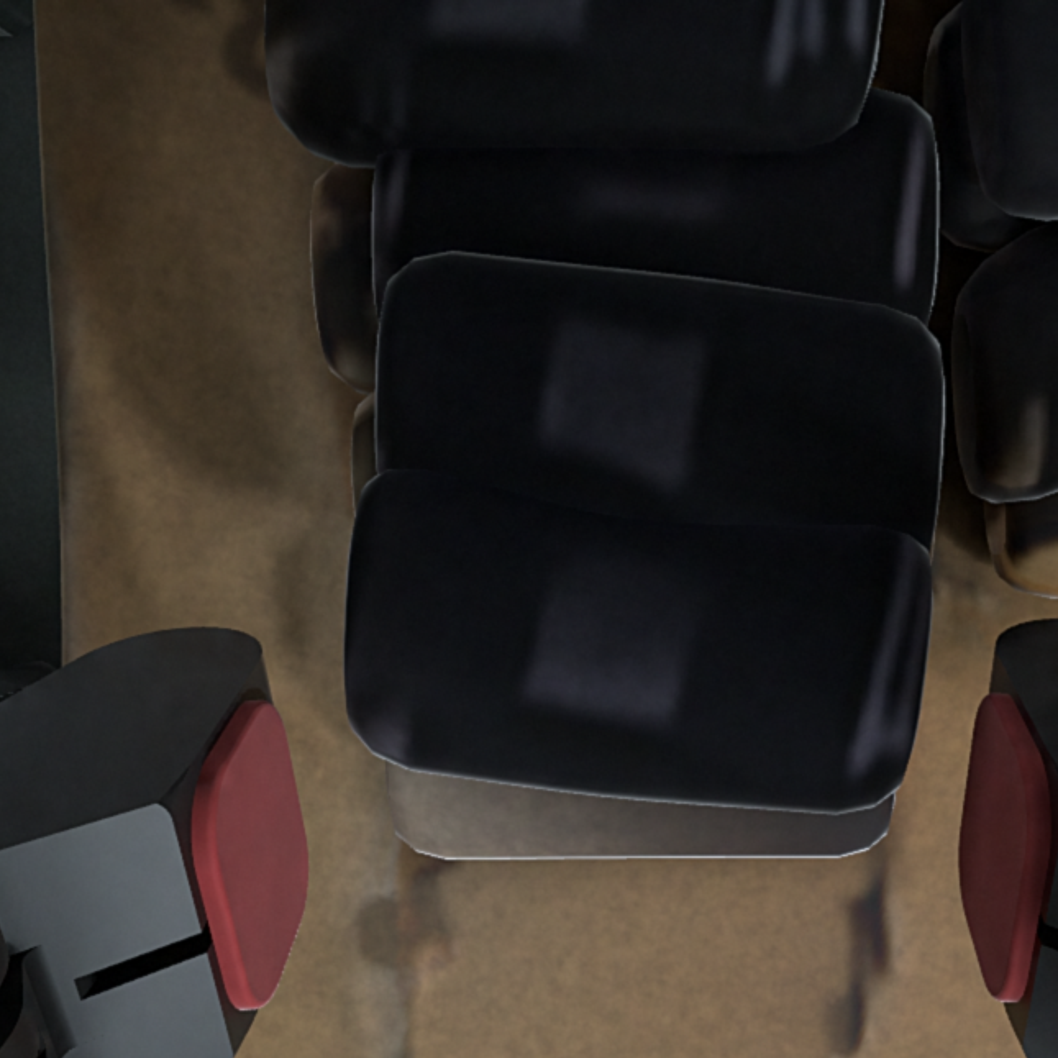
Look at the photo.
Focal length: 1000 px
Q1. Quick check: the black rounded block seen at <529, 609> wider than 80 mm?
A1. No

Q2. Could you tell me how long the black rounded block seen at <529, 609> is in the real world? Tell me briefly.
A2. Roughly 74 mm.

